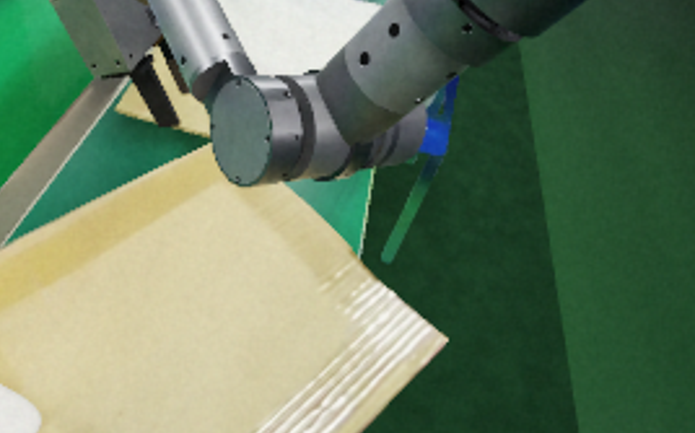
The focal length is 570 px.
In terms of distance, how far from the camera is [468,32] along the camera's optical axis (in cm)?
23.5

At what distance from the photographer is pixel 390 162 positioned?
35.4 cm

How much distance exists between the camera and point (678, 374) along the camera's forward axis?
166.7 centimetres

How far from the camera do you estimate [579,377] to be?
157.7 centimetres

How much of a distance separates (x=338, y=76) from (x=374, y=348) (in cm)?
29.5

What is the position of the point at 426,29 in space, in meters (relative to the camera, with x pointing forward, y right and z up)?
(0.240, 0.032, 0.081)

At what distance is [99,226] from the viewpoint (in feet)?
1.683

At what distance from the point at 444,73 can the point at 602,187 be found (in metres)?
2.047

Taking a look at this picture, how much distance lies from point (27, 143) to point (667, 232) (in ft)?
6.666

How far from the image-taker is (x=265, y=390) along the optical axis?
462mm

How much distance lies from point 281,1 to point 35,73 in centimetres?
40.6

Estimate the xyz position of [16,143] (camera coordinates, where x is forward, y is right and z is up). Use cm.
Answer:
(61.6, -38.9, 8.6)

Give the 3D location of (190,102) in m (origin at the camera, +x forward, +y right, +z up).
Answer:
(0.696, -0.205, 0.149)

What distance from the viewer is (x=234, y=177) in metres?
0.299

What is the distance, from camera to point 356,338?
1.688 ft

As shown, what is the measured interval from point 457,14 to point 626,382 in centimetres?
160.5

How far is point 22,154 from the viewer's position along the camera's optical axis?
60.8 centimetres
